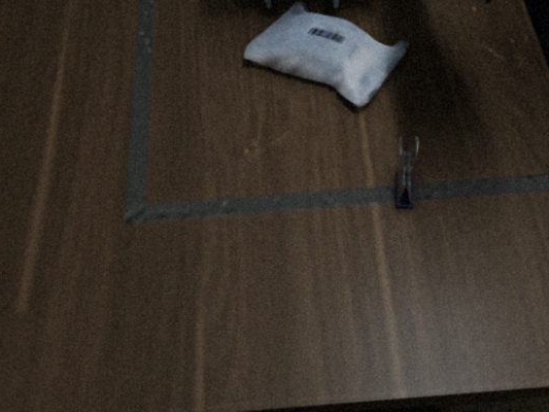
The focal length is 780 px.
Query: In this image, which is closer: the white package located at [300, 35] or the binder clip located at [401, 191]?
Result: The binder clip.
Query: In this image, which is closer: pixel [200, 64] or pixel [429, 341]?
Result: Pixel [429, 341].
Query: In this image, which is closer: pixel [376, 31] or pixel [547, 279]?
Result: Pixel [547, 279].
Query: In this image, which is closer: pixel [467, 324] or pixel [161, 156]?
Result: Pixel [467, 324].
